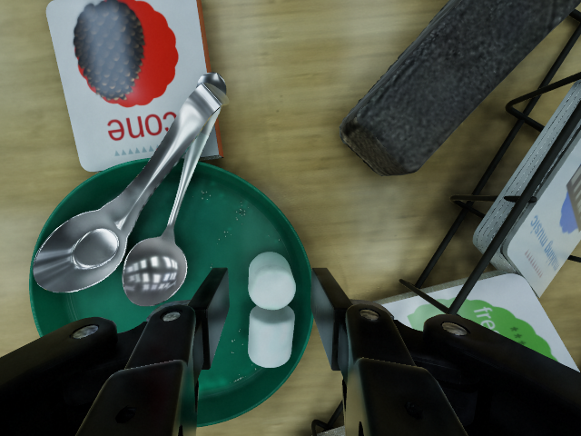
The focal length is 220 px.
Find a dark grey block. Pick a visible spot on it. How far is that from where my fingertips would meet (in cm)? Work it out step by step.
Where the fingertips would meet: pixel (270, 286), depth ≈ 10.6 cm
Dark grey block: pixel (429, 93), depth ≈ 11.6 cm
Ahead = object depth - fingertip depth = 11.6 - 10.6 = 1.0 cm
Right of the fingertips ≈ 8.6 cm
Down from the fingertips ≈ -10.0 cm
Total distance = √(ahead² + right² + down²) = √(1.0² + 8.6² + (-10.0)²) = 13.2 cm
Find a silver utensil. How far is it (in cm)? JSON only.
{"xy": [67, 253], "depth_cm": 14.5}
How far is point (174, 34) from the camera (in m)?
0.128
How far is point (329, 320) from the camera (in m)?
0.072
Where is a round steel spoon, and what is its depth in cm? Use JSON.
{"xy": [149, 263], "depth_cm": 15.2}
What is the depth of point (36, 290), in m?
0.142
